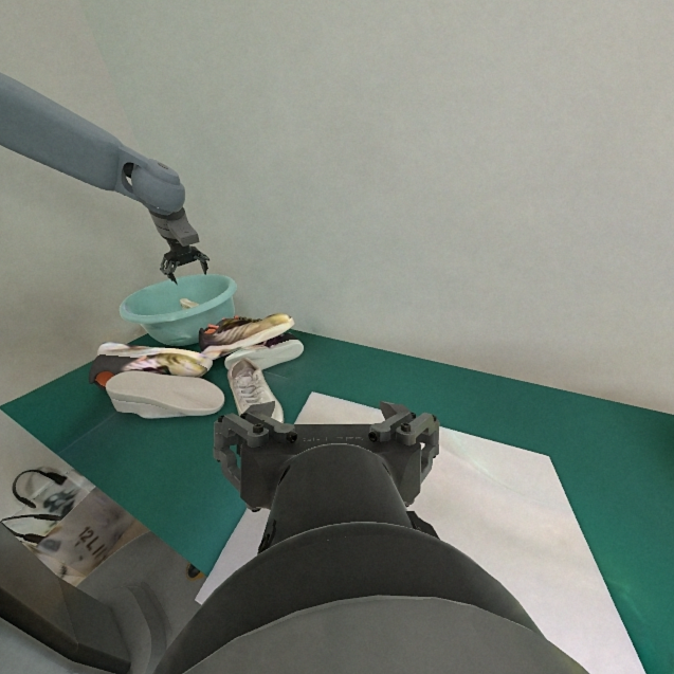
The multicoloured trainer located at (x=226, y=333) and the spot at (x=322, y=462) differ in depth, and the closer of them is the spot at (x=322, y=462).
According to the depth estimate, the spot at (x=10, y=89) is 32.4 centimeters from the camera.
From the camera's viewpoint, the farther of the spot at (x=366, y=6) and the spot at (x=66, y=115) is the spot at (x=366, y=6).
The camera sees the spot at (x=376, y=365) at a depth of 65.9 centimeters.
